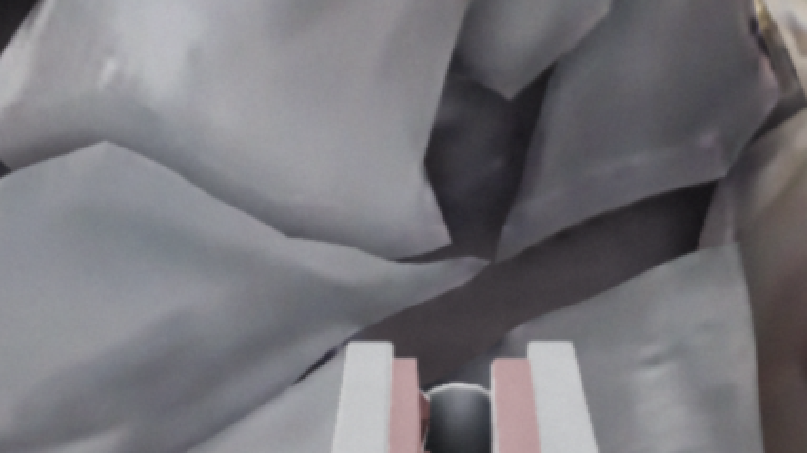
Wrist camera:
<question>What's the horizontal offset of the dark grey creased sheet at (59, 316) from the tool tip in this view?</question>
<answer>Just about 4.9 cm to the left.</answer>
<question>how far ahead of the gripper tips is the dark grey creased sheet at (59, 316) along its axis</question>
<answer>4.9 cm or so.</answer>
